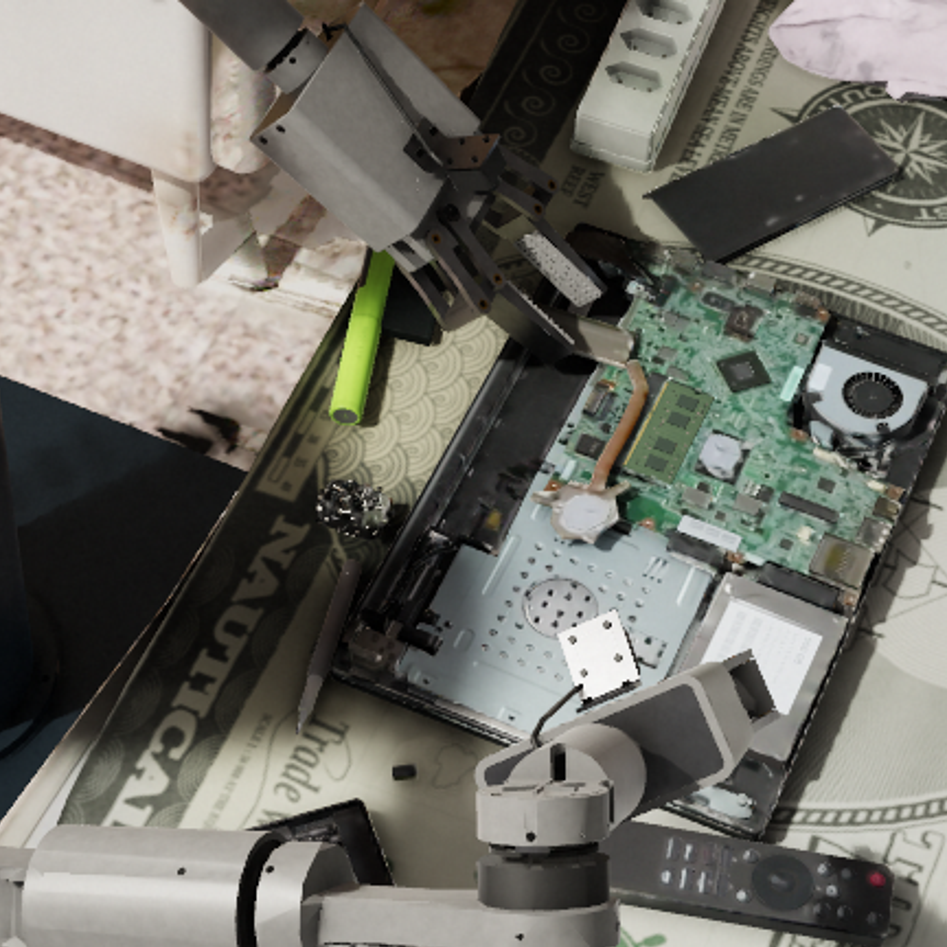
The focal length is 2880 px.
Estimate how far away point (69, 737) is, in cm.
147.2
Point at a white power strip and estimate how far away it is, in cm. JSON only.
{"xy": [623, 95], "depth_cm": 172.6}
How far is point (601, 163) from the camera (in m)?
1.738
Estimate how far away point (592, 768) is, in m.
1.024
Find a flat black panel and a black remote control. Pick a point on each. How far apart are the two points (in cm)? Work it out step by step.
Flat black panel: pixel (785, 178), depth ≈ 173.6 cm
Black remote control: pixel (724, 875), depth ≈ 143.6 cm
Gap in the image plane ≈ 38.7 cm
Depth gap = 173.6 − 143.6 = 30.0 cm
Total distance = √(gap in the image plane² + depth gap²) = √(38.7² + 30.0²) = 49.0 cm
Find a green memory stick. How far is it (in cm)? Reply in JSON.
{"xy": [665, 446], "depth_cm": 158.4}
